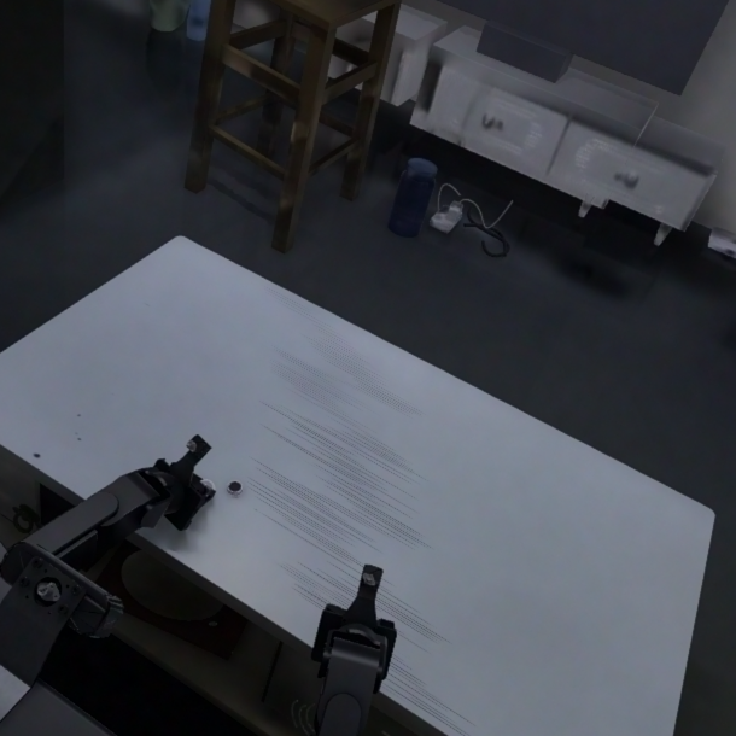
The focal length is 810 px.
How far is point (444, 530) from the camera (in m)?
1.392
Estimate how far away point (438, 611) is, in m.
1.269
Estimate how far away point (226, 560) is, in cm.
125.8
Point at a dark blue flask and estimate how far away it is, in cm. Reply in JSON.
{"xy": [413, 180], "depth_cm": 279.6}
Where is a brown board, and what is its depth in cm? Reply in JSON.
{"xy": [218, 634], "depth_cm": 149.5}
